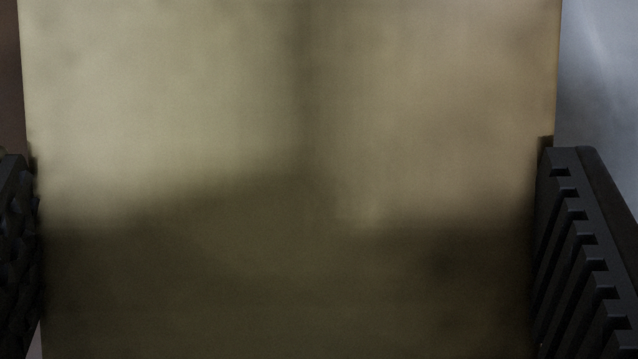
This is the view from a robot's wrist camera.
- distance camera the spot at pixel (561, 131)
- 149 mm
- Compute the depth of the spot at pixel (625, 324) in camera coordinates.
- 74 mm
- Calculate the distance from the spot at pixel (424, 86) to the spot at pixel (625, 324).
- 41 mm
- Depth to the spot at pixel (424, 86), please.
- 96 mm
